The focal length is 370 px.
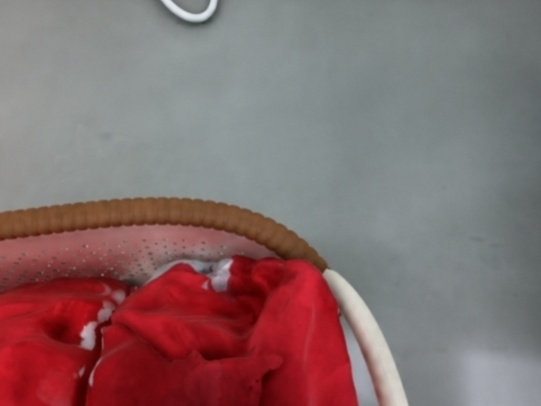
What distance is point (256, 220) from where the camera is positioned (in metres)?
0.17

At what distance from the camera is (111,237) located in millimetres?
190

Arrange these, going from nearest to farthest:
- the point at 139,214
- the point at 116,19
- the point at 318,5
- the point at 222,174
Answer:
1. the point at 139,214
2. the point at 222,174
3. the point at 116,19
4. the point at 318,5

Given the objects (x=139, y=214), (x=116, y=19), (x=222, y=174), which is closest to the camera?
(x=139, y=214)

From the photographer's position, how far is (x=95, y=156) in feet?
1.07

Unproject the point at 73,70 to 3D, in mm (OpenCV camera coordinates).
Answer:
(-203, -135, 348)

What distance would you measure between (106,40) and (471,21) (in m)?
0.39

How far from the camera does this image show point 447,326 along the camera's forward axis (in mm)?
334

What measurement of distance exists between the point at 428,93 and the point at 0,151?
0.42 m

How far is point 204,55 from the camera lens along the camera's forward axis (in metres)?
0.38

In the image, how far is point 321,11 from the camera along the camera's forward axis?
0.42 m

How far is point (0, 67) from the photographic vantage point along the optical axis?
1.102 feet

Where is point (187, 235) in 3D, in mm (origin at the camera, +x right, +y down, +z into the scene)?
(-49, 18, 198)

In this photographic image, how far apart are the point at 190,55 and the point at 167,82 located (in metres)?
0.04

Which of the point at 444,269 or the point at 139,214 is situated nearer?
the point at 139,214

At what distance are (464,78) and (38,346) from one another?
44.3cm

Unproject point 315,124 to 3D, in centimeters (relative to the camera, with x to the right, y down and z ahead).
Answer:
(3.8, -7.6, 37.4)

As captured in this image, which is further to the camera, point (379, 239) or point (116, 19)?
point (116, 19)

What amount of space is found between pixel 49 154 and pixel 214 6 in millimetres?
226

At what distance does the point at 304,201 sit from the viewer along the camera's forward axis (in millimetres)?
347

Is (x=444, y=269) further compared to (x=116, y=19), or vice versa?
(x=116, y=19)

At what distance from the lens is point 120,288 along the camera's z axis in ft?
0.80

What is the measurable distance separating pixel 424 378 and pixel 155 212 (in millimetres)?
270
